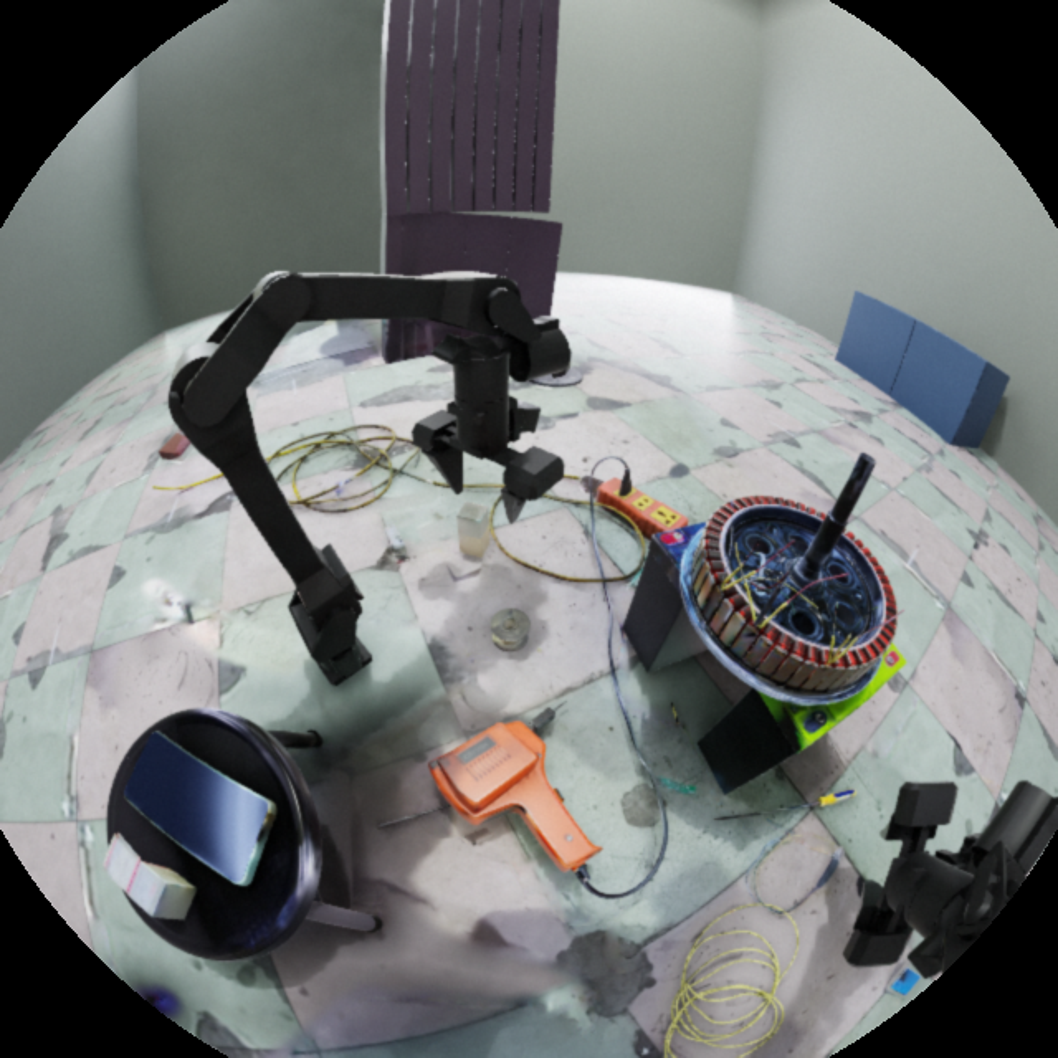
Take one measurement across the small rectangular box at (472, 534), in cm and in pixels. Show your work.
True size ≈ 8.1 cm
Edges: (472, 502), (472, 555)
Size in the image = 555 − 502 = 53 px
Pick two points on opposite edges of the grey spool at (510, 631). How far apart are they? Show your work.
True size ≈ 5.4 cm
Edges: (510, 608), (510, 650)
Size in the image = 650 − 608 = 42 px
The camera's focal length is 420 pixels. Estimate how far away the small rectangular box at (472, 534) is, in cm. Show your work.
Depth = focal length × true size / size in the image = 420 × 8.1 / 53 = 64.2 cm
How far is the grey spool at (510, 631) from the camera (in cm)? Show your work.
Depth = focal length × true size / size in the image = 420 × 5.4 / 42 = 54.0 cm
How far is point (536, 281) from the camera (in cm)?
128.6
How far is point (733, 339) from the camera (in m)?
1.743
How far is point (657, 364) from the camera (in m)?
1.315
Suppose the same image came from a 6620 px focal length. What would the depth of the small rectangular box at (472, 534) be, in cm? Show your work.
Depth = focal length × true size / size in the image = 6620 × 8.1 / 53 = 1011.7 cm
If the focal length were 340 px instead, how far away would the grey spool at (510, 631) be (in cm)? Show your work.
Depth = focal length × true size / size in the image = 340 × 5.4 / 42 = 43.7 cm
